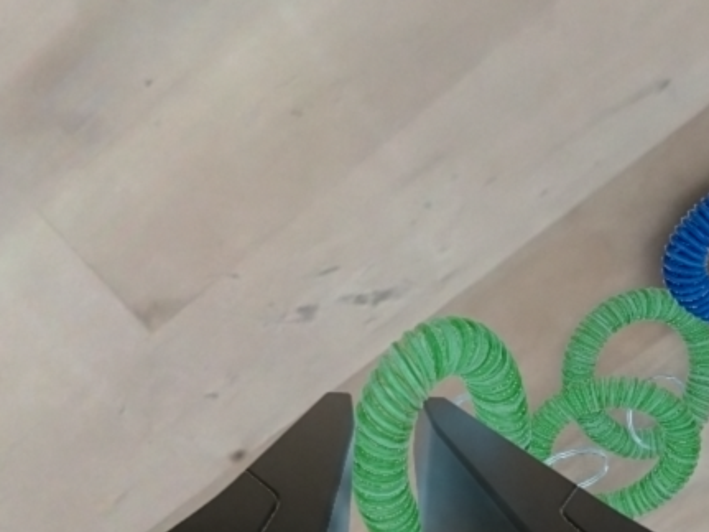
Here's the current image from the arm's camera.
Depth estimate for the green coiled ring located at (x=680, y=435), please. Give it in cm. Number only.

19.2

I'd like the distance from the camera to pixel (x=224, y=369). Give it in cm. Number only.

20.0

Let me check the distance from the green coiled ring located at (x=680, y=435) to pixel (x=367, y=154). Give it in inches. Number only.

4.4

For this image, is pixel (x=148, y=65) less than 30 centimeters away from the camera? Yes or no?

yes

